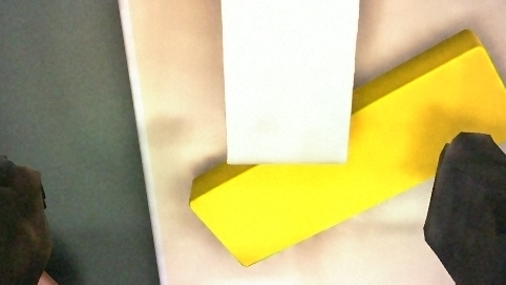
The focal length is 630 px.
Up/down (gripper camera) from the gripper's centerline to the spot at pixel x=95, y=253: Down.
planar fingertip move to the spot at pixel x=462, y=18: Right by 47 mm, then up by 6 mm.
the spot at pixel x=95, y=253 side relative to gripper (left/right): Left.
the spot at pixel x=87, y=175 depth (from camera): 164 mm.
the spot at pixel x=95, y=253 along-axis offset from the gripper tips: 64 mm.
the spot at pixel x=87, y=175 lateral offset from jaws: Left by 41 mm.
